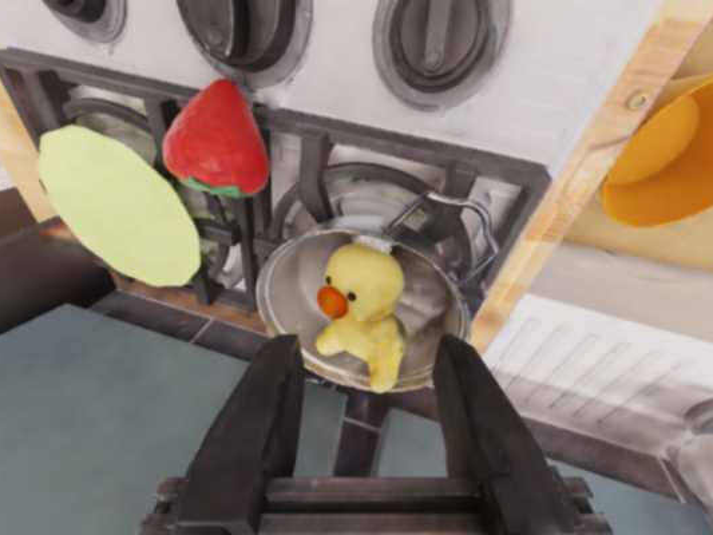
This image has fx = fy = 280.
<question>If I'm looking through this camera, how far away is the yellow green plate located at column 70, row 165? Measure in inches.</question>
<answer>Approximately 6.0 inches.</answer>
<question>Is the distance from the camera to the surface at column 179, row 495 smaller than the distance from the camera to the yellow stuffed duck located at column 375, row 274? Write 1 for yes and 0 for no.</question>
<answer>1</answer>
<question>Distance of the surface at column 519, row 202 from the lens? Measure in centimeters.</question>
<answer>Somewhere near 12.4 centimeters.</answer>
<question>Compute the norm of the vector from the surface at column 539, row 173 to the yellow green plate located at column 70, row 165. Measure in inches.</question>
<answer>Around 9.1 inches, point to point.</answer>
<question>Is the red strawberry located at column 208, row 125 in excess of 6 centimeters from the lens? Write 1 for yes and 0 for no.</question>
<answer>1</answer>
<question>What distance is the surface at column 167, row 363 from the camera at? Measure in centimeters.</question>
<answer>About 18.9 centimeters.</answer>
